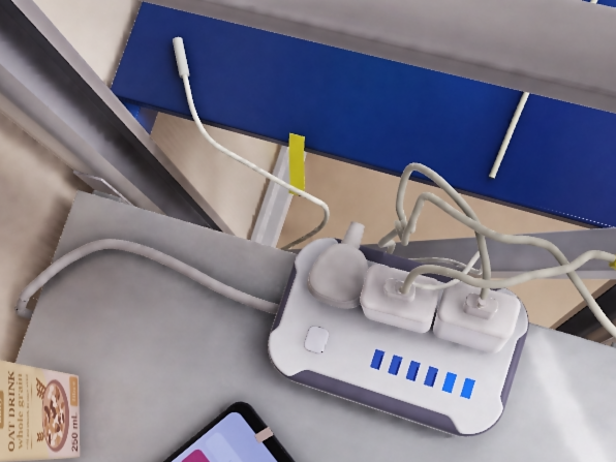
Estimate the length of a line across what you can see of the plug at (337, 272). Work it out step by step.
True size ≈ 4.7 cm
Opposite edges: (330, 305), (347, 229)
Size in the image = √((347 − 330)² + (305 − 229)²) = 78 px
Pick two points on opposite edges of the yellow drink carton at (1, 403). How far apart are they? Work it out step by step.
True size ≈ 5.5 cm
Opposite edges: (1, 359), (1, 461)
Size in the image = 461 − 359 = 102 px
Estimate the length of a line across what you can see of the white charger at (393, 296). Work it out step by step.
True size ≈ 4.0 cm
Opposite edges: (362, 288), (435, 308)
Size in the image = √((435 − 362)² + (308 − 288)²) = 76 px
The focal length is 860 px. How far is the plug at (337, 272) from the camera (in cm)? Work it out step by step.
Distance = focal length × true size ÷ size in the image = 860 × 4.7 ÷ 78 = 51.8 cm
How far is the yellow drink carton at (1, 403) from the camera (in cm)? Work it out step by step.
Distance = focal length × true size ÷ size in the image = 860 × 5.5 ÷ 102 = 46.4 cm
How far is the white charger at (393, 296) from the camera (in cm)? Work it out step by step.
Distance = focal length × true size ÷ size in the image = 860 × 4.0 ÷ 76 = 45.3 cm
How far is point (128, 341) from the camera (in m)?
0.577
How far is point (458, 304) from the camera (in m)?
0.462
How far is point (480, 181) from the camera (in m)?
0.568
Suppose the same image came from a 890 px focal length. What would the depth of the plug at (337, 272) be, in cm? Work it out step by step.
Distance = focal length × true size ÷ size in the image = 890 × 4.7 ÷ 78 = 53.6 cm
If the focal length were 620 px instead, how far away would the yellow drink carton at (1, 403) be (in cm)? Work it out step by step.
Distance = focal length × true size ÷ size in the image = 620 × 5.5 ÷ 102 = 33.4 cm
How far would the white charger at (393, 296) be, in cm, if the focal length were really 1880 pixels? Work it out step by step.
Distance = focal length × true size ÷ size in the image = 1880 × 4.0 ÷ 76 = 98.9 cm
